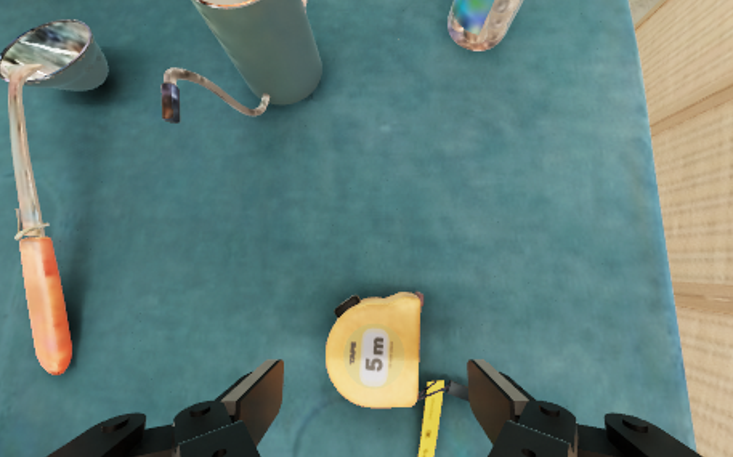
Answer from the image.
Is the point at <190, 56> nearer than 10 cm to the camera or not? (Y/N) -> N
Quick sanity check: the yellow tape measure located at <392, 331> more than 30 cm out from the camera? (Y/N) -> N
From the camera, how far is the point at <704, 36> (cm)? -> 62.5 cm
